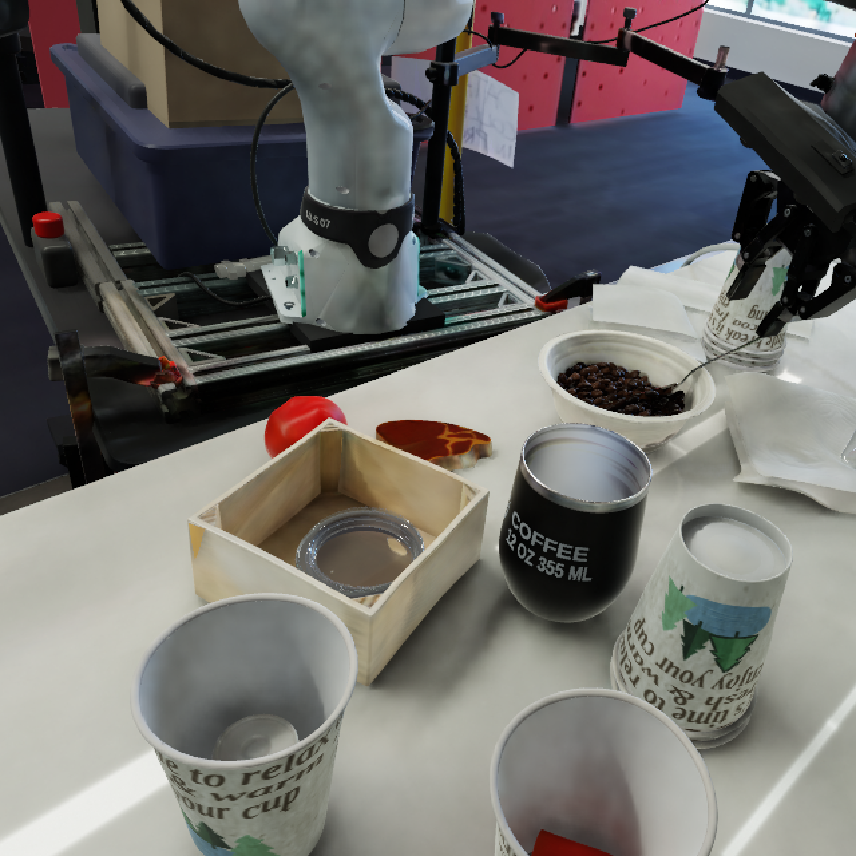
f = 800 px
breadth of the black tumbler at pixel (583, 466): 0.083 m.
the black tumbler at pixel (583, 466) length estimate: 0.125 m.
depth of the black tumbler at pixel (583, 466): 0.532 m.
